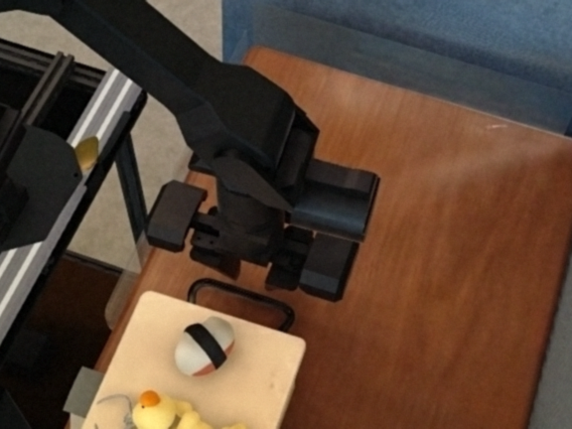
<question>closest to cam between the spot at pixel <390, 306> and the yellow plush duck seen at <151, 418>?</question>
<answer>yellow plush duck seen at <151, 418></answer>
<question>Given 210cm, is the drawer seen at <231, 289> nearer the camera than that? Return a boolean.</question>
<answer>True</answer>
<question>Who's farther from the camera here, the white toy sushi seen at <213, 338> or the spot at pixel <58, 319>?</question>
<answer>spot at pixel <58, 319></answer>
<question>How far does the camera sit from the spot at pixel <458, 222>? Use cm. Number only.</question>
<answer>104.6</answer>
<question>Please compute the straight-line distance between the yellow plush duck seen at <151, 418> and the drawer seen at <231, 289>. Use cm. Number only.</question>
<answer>19.3</answer>
